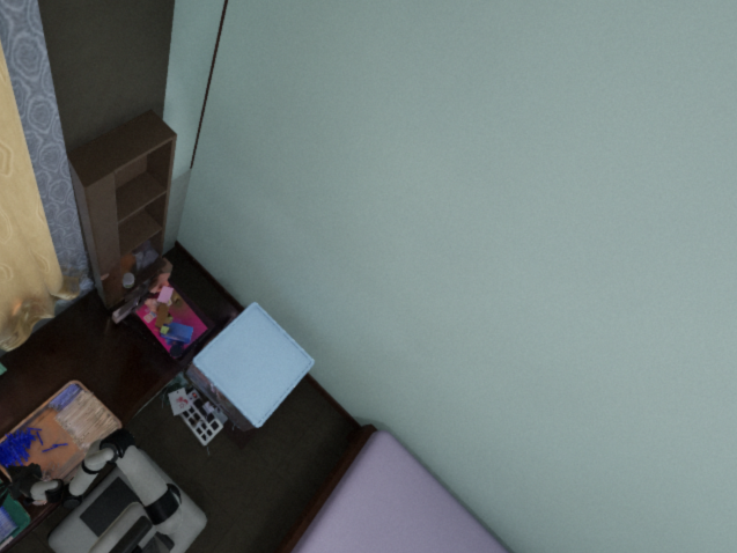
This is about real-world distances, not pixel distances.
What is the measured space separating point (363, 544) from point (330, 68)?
195.5cm

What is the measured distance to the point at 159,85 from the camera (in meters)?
1.24

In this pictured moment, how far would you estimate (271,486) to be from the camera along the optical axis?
236.6cm

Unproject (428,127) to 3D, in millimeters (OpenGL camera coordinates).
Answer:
(143, 380, -1166)

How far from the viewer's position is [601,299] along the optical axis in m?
1.23

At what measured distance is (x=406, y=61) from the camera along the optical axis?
3.543 feet

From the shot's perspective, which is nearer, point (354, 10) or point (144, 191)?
point (354, 10)

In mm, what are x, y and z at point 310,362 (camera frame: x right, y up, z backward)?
(-288, -401, -2148)

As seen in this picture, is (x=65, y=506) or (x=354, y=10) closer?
(x=354, y=10)

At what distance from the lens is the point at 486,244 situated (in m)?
1.31

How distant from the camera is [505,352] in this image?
5.115ft

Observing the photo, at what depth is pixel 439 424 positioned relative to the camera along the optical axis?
6.912 feet

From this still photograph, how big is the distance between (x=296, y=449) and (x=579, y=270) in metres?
1.84

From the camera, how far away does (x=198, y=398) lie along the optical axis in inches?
90.78

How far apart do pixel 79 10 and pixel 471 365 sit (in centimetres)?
154.5

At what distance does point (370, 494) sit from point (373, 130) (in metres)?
1.69

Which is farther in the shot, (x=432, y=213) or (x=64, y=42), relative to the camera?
(x=432, y=213)
